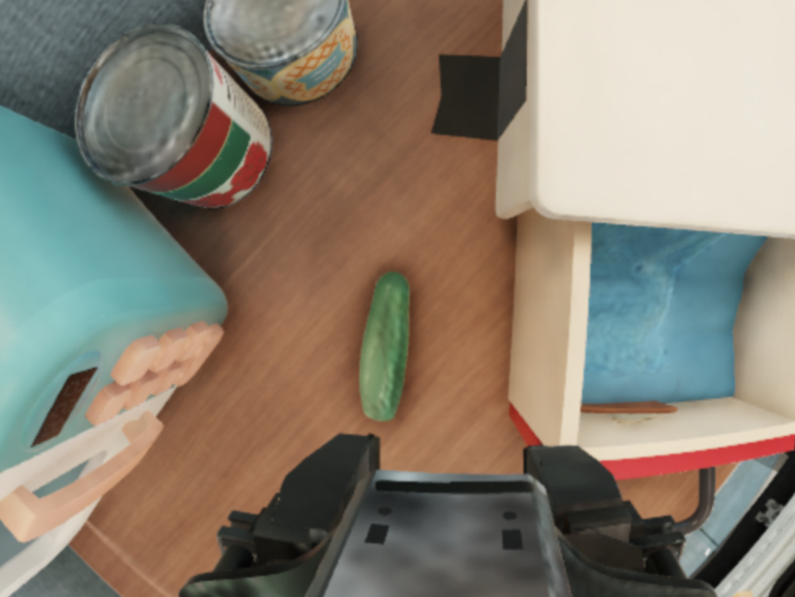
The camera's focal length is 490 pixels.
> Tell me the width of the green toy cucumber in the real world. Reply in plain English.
From the image, the width of the green toy cucumber is estimated at 2.1 cm.
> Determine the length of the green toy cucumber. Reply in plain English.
Judging from the image, the green toy cucumber is about 7.0 cm long.
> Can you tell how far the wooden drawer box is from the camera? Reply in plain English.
The distance from the camera to the wooden drawer box is 14.8 cm.
